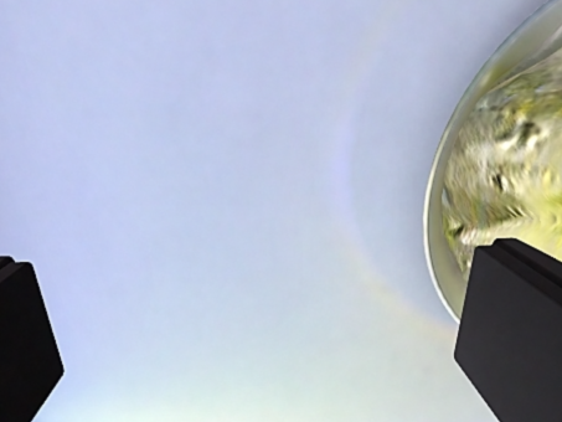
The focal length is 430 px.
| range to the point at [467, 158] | 20.3 cm |
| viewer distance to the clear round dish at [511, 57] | 20.1 cm |
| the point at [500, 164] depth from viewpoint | 19.6 cm |
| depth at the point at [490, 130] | 19.8 cm |
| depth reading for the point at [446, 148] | 20.4 cm |
